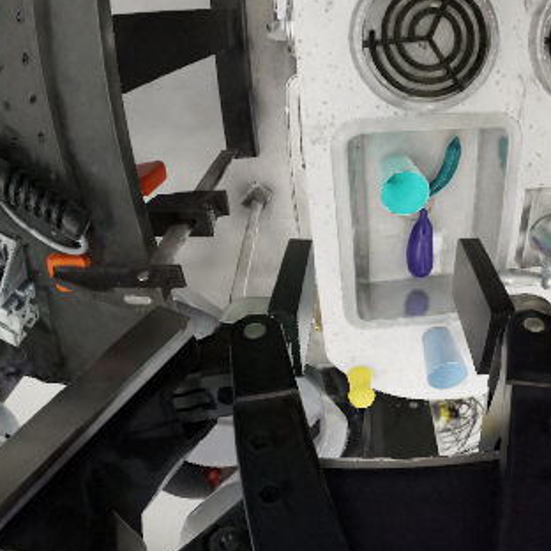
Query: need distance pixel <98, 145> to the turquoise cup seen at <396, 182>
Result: around 321 mm
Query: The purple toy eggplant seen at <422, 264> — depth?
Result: around 468 mm
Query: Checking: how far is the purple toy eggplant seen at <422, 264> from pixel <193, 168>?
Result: around 696 mm
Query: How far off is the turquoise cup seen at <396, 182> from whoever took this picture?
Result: around 440 mm
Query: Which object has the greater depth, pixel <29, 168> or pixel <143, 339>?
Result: pixel <29, 168>
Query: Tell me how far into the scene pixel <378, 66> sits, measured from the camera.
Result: around 298 mm
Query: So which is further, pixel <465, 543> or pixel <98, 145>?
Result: pixel <98, 145>
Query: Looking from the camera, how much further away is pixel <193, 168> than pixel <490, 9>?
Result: around 741 mm
